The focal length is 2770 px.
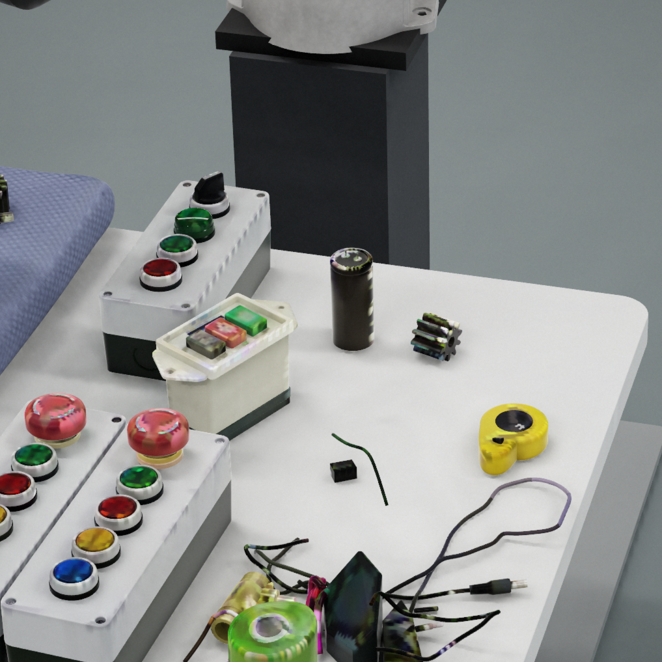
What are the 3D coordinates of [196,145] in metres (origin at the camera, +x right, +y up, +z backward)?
(-0.187, 0.257, -3.833)

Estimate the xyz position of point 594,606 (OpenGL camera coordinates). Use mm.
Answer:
(281, -294, -2943)

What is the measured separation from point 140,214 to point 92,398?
1750 millimetres

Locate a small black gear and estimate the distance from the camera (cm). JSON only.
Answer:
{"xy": [436, 334], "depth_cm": 196.3}

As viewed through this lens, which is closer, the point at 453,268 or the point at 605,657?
the point at 605,657

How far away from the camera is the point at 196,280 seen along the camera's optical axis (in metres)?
1.95

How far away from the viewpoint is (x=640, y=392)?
330.0cm

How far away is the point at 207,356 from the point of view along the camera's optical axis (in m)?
1.86

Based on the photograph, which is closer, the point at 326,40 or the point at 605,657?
the point at 326,40

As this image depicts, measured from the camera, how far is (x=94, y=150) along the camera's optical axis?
12.558 feet

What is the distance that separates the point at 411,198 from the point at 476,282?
0.45 metres

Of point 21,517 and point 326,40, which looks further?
point 326,40

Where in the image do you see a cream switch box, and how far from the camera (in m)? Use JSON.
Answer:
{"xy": [209, 372], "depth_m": 1.842}

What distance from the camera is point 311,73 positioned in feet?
7.76

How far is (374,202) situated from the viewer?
241.8 centimetres

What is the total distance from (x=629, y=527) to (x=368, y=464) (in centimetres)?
123.4

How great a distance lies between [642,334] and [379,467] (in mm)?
249

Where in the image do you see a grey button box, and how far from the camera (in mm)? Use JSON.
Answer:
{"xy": [164, 519], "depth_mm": 1716}

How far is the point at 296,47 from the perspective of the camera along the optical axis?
2.36 meters

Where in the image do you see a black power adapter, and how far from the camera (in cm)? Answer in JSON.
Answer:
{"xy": [361, 580], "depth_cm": 170.6}

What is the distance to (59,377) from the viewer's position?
196.7cm
